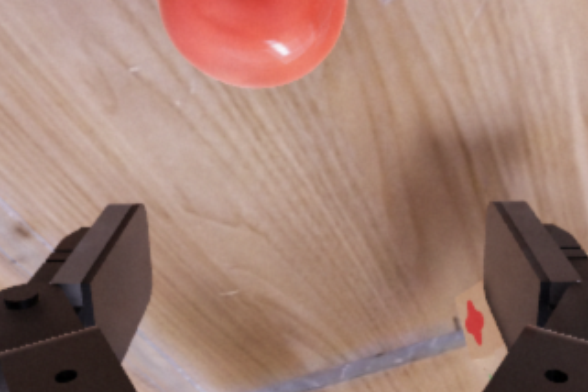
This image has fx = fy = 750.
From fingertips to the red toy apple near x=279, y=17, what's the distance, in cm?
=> 7.7 centimetres
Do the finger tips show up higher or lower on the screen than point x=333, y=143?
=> Lower
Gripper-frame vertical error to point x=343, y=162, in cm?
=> 3.7 centimetres down
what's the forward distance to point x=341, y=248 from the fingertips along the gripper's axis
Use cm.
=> 18.5 centimetres
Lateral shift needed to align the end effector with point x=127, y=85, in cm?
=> 7.3 centimetres to the left
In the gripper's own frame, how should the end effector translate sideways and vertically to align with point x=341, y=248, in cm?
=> 1.1 centimetres to the right / 8.9 centimetres down
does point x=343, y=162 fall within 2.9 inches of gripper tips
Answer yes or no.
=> No
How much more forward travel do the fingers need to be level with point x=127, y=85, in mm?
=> 133 millimetres
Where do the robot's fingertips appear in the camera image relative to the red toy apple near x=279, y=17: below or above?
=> Below
